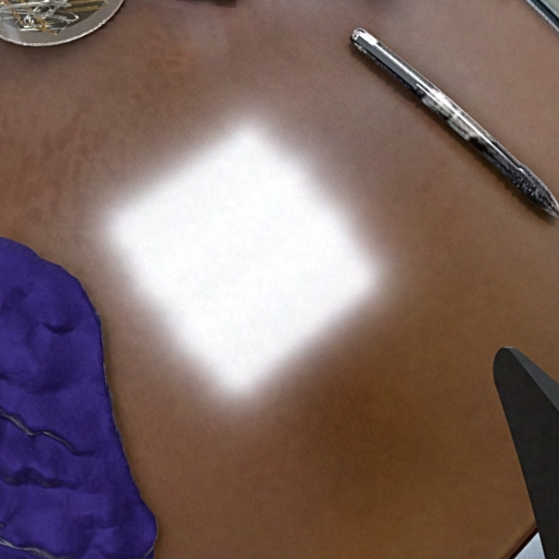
point (76,198) z-depth = 0.259 m
shallower of point (138,12) and point (253,426) = point (253,426)
lens-to-point (476,457) distance = 0.260 m
depth to point (547,435) = 0.084 m
point (97,129) depth value = 0.270 m
distance camera to point (372,499) = 0.248 m
